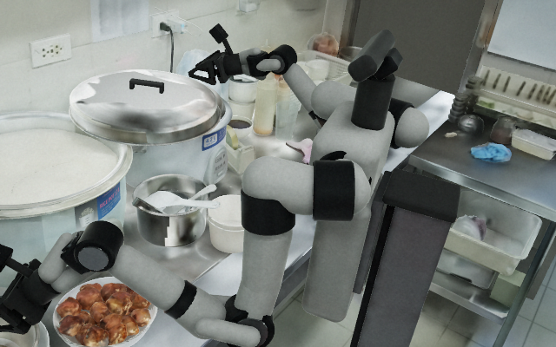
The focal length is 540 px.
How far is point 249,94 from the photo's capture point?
202.3 cm

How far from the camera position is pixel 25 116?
1.393 m

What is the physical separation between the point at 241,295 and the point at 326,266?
0.635ft

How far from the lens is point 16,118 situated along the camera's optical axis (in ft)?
4.541

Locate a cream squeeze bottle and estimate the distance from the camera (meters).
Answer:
[265,86], 1.906 meters

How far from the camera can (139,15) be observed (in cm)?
167.0

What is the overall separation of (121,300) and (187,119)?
0.482 meters

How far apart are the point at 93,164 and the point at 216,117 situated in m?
0.350

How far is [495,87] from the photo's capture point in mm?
2302

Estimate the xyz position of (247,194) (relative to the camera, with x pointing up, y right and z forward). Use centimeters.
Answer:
(-3.3, -4.7, 83.4)

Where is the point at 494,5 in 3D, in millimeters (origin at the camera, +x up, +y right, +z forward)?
(679, 875, 2187)

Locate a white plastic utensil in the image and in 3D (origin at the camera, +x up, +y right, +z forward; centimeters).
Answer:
[155, 199], at (-7.1, -32.5, 144.3)

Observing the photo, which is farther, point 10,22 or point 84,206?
point 10,22

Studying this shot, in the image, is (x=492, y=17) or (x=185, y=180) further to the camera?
(x=492, y=17)

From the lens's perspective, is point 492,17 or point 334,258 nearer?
point 334,258

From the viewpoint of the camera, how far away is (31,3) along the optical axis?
136.0 cm

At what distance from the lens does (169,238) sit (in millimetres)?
1382

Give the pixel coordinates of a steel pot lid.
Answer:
[142,118]

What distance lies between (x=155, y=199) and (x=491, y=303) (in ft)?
4.632

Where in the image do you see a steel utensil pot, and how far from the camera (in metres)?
(149, 230), 1.381 metres

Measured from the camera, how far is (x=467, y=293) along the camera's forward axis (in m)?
2.152
